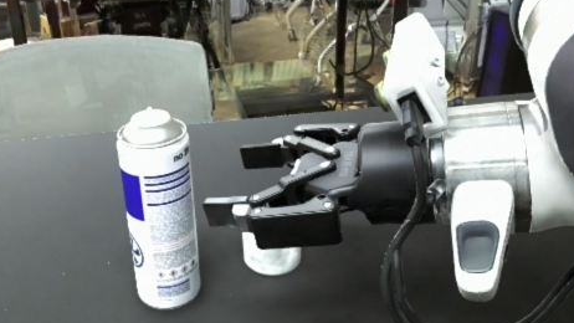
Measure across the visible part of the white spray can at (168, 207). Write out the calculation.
Real size ~ 5.7 cm
Edge pixels: (126, 213), (193, 205)
Size in the image = sqrt((193 - 126)**2 + (213 - 205)**2) = 67 px
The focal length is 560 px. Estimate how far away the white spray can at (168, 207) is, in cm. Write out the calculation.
Depth = focal length * real size / size in the image = 560 * 5.7 / 67 = 47.6 cm
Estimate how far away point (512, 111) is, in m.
0.352
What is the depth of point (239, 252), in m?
0.579
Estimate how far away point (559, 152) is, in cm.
31.1
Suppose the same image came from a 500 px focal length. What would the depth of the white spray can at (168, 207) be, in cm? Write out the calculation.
Depth = focal length * real size / size in the image = 500 * 5.7 / 67 = 42.5 cm
